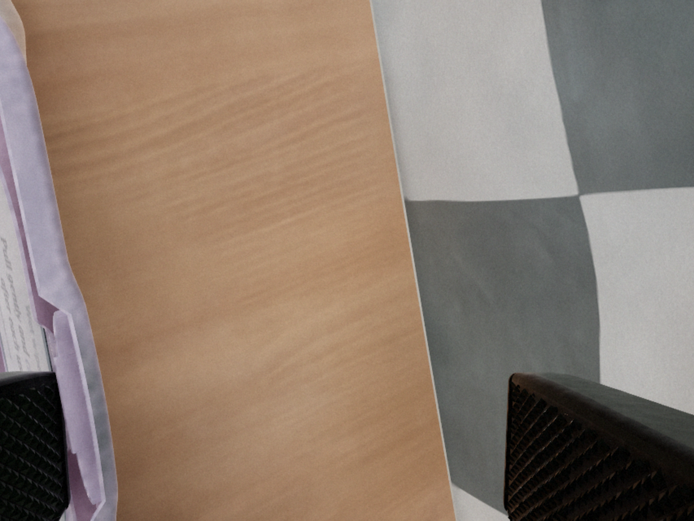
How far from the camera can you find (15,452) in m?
0.07

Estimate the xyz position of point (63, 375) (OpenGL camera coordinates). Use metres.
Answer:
(-0.038, -0.016, -0.075)

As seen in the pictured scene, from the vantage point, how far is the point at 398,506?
0.28 meters

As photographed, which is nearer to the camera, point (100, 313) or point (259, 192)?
point (100, 313)

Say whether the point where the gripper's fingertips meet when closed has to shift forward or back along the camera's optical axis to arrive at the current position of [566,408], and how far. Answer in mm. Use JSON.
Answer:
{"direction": "back", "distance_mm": 21}

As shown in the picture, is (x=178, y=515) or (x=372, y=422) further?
(x=372, y=422)

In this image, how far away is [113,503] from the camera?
0.08 m

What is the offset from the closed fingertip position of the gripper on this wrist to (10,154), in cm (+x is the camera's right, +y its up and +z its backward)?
(-3.2, 3.7, 1.2)

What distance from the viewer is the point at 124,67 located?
193 millimetres

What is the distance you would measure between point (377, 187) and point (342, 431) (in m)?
0.11

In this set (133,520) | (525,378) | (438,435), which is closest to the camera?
(525,378)

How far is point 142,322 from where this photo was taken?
0.676 feet

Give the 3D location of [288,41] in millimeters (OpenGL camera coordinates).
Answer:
(-23, 87, -221)

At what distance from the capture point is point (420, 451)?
27.9 centimetres

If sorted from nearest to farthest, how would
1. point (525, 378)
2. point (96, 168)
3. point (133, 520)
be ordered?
point (525, 378), point (96, 168), point (133, 520)

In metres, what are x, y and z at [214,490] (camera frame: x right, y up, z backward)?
(-0.055, -0.094, -0.228)

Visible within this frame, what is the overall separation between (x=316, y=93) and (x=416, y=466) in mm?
186

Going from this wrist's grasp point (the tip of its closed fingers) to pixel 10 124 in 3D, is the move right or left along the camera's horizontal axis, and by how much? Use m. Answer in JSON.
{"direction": "left", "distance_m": 0.031}

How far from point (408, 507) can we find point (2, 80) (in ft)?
0.88

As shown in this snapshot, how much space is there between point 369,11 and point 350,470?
0.677 ft

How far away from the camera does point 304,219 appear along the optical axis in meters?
0.23

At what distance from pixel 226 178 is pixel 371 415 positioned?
0.13m

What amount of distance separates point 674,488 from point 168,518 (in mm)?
220

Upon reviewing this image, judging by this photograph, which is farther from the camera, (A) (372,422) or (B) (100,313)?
(A) (372,422)

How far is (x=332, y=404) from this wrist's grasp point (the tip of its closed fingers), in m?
0.18

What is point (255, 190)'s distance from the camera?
221mm

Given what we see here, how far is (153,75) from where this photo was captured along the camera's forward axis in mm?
198
